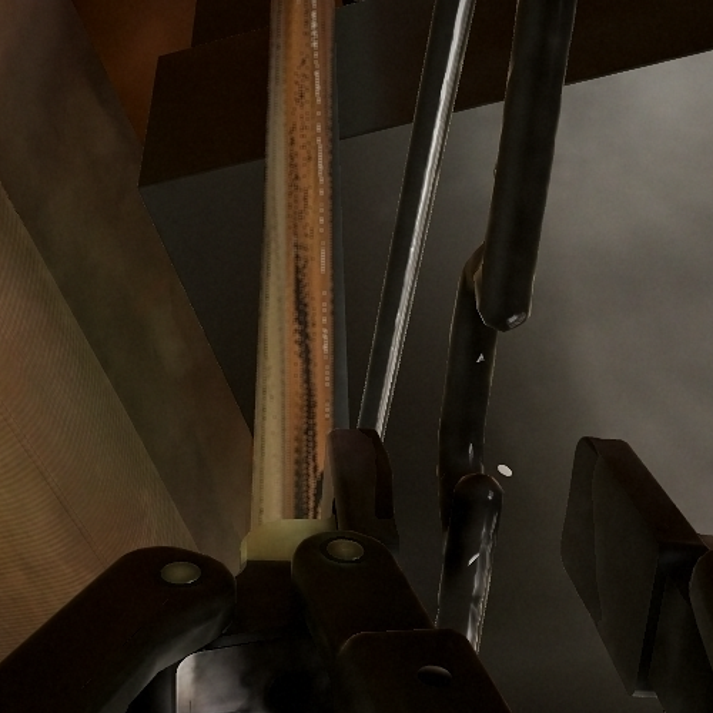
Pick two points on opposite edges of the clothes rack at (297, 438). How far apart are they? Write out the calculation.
Real span ≈ 2.4 cm
Opposite edges: (261, 264), (343, 267)
Span in the image = √((343 − 261)² + (267 − 264)²) = 82 px
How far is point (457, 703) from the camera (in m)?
0.09
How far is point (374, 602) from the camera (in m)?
0.12
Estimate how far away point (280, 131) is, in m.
0.37
